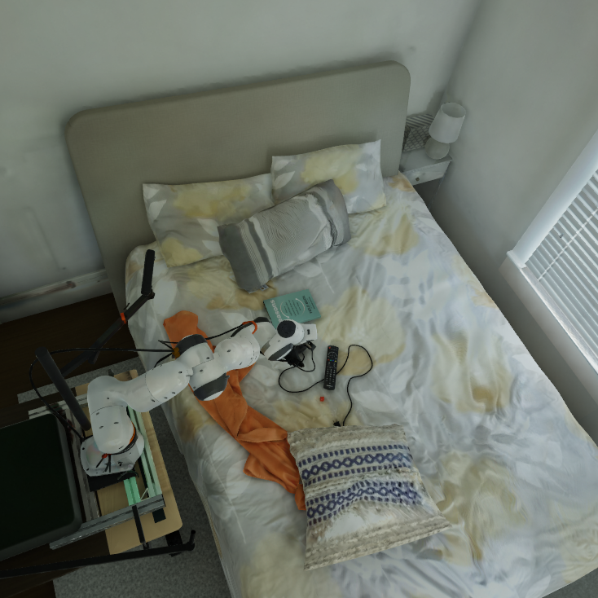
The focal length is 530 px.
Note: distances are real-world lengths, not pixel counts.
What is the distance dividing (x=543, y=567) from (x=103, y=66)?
2552 millimetres

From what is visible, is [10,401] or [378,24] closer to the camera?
[378,24]

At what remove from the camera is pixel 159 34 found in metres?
2.091

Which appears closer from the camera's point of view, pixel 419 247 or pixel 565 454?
pixel 565 454

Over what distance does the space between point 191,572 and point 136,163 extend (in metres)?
1.870

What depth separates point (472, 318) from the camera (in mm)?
2606

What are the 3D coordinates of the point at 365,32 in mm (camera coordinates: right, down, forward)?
(313, -1258, 2513)

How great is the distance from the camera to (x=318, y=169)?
8.605ft

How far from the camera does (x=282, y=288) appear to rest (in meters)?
2.580

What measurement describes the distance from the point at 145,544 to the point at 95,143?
158.2 cm

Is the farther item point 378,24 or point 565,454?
point 378,24

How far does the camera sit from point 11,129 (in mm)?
2147

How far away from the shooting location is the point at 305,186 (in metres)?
2.637

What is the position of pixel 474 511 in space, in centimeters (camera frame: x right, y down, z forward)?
(67.9, 82.0, 207.0)

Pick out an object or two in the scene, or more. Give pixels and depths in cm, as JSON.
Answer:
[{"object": "gray striped pillow", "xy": [307, 211], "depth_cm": 252.9}, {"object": "black remote control", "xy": [329, 383], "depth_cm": 231.4}, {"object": "bedside lamp", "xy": [449, 118], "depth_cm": 291.1}]

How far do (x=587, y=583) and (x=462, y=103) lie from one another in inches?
101.89

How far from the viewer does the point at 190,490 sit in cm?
265.9

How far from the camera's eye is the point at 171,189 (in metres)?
2.468
